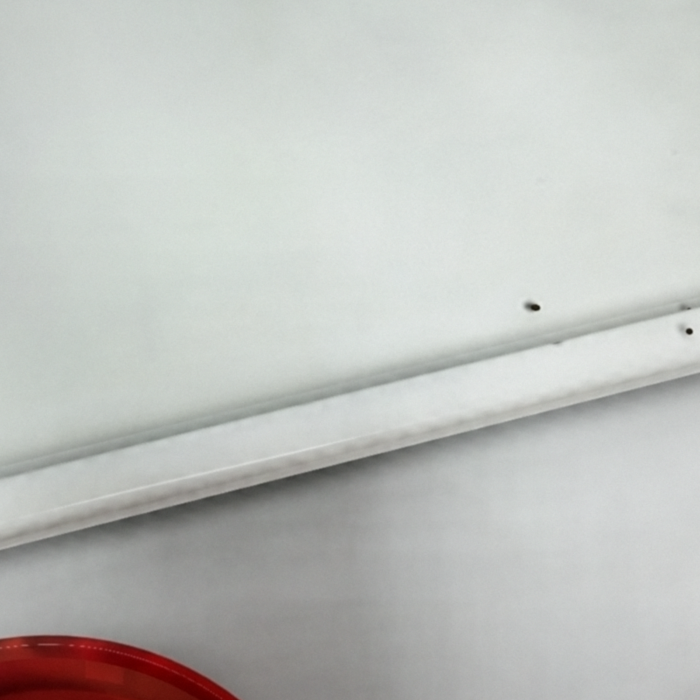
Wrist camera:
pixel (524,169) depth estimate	27.0 cm
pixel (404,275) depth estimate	25.8 cm
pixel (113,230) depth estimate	26.1 cm
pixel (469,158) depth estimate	27.0 cm
